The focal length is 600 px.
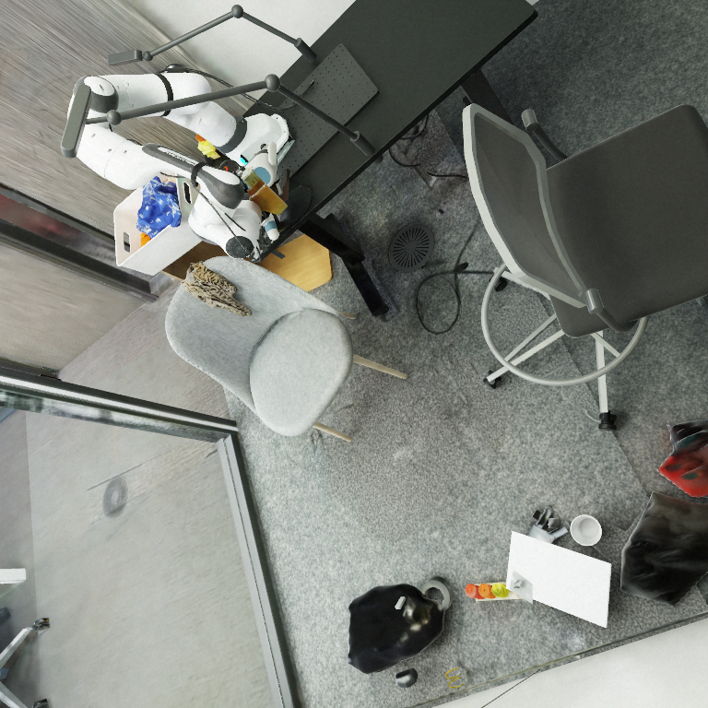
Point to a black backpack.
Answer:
[404,619]

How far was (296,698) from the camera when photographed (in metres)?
2.33

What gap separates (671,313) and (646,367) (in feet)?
0.64

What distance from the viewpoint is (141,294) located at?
11.221 feet

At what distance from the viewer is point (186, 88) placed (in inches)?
65.74

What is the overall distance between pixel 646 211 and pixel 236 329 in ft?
4.64

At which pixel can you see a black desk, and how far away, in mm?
(390, 71), 1847 mm

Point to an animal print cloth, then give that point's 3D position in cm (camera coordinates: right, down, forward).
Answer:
(217, 293), at (-47.7, -21.0, 208.5)

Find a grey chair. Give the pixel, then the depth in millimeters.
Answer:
(300,353), 2154 millimeters

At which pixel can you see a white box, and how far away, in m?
(548, 573), 1.904 m

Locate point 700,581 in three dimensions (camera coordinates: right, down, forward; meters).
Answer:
(1.016, 0.667, 1.757)

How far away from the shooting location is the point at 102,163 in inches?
56.65

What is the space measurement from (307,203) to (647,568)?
4.928ft

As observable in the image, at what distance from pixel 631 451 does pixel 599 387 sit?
230 mm

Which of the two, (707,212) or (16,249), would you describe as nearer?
(707,212)

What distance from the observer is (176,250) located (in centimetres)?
233.4

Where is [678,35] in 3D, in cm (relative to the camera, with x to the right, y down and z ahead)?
(118.8, -116.7, 219.5)

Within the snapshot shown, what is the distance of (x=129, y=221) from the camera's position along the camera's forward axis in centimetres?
249.1

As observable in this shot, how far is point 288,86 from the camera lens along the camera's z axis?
210.7cm

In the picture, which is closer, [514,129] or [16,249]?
[514,129]

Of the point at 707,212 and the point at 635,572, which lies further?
the point at 635,572

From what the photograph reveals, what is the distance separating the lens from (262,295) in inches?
86.06
